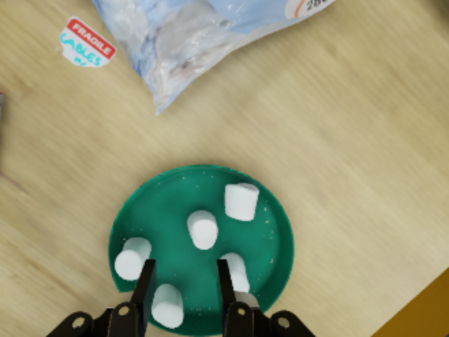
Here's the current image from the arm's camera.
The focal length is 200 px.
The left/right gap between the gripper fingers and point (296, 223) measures 11.7 centimetres to the right.
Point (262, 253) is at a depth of 22.0 centimetres.
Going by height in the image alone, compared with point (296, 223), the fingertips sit lower.
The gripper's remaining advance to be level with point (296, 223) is 7.8 centimetres.
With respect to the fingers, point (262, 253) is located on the right.
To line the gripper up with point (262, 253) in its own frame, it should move 7.9 centimetres to the right and 3.1 centimetres down.
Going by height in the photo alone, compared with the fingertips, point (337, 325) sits lower.
